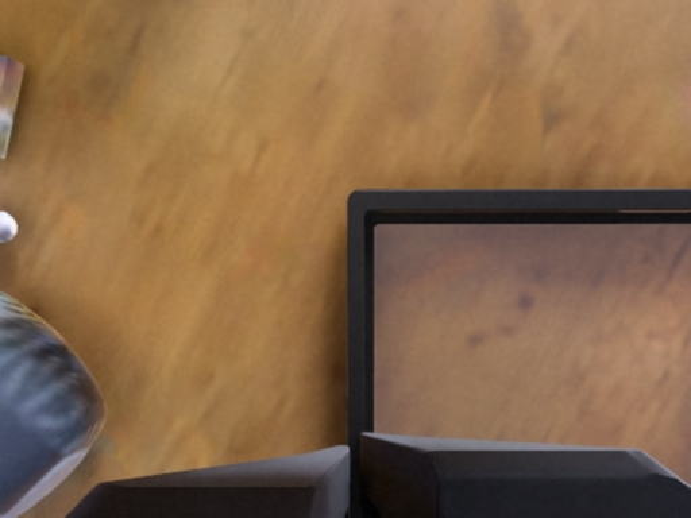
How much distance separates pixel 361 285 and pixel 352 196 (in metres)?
0.02

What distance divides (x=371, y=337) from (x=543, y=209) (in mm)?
45

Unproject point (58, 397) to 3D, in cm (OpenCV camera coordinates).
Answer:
(-5.3, 2.5, 9.1)

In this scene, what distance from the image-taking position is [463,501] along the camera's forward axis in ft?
0.11

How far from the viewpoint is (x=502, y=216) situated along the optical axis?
109 millimetres

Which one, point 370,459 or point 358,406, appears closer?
point 370,459

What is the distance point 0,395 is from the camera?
8.5 centimetres

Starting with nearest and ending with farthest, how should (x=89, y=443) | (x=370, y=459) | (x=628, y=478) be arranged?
1. (x=628, y=478)
2. (x=370, y=459)
3. (x=89, y=443)

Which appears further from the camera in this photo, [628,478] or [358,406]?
[358,406]

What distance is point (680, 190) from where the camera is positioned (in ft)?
0.33

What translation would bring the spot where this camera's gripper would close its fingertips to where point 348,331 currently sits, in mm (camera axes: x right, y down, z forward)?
(-1, -32, -7)

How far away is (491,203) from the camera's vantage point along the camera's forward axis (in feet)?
0.33

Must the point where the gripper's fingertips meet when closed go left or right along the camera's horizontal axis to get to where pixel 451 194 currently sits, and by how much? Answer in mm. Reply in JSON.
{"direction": "right", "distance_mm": 20}

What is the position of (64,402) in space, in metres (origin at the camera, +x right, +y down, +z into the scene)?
(-0.052, 0.026, 0.091)

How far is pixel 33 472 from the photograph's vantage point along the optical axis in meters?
0.09

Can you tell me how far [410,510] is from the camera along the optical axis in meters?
0.04

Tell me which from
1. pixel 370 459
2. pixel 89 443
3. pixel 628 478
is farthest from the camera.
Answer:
pixel 89 443

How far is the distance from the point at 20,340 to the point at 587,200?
0.11 metres

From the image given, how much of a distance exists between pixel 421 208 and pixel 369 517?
0.06 m

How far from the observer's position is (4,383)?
8.6cm

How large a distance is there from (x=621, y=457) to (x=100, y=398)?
0.10 meters

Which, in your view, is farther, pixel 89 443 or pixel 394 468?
pixel 89 443

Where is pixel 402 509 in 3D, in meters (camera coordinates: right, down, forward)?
(0.006, 0.025, 0.048)

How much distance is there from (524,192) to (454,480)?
0.08 metres

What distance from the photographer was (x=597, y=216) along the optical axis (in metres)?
0.11

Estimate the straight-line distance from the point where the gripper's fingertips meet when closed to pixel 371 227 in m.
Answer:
0.05
